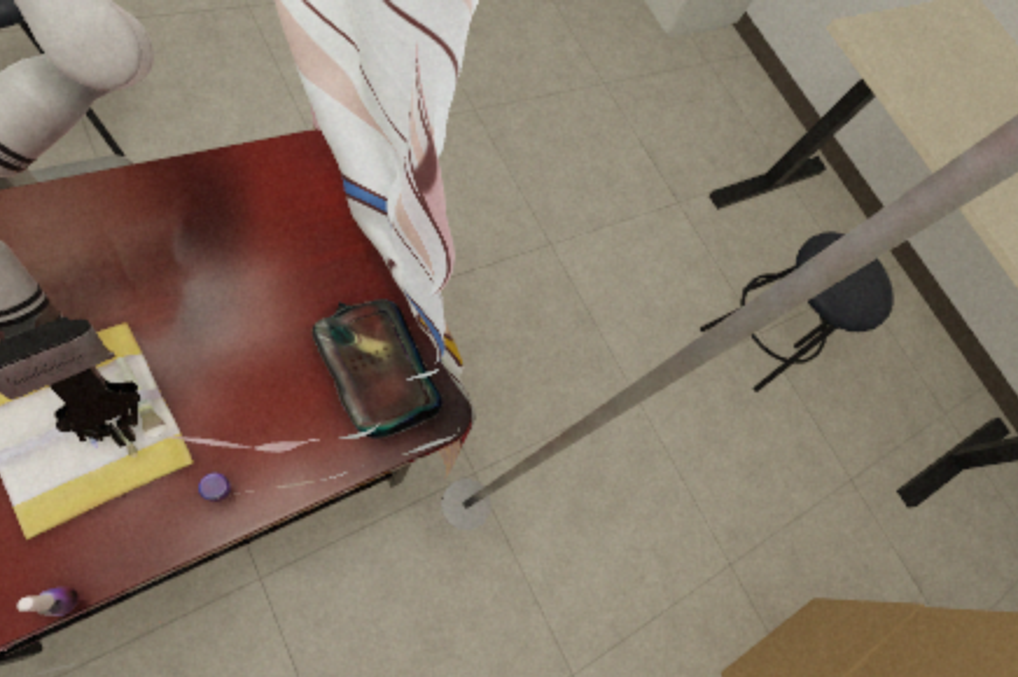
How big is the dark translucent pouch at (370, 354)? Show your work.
True size ≈ 21.0 cm
Edge pixels: (347, 305), (405, 429)
Size in the image = √((405 - 347)² + (429 - 305)²) = 137 px
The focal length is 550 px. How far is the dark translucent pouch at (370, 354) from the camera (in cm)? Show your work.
Depth = focal length · true size / size in the image = 550 · 21.0 / 137 = 84.3 cm
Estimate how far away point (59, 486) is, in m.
0.68
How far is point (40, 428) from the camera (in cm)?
70.0
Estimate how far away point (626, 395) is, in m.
0.59
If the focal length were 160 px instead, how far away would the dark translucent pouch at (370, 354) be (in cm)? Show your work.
Depth = focal length · true size / size in the image = 160 · 21.0 / 137 = 24.5 cm
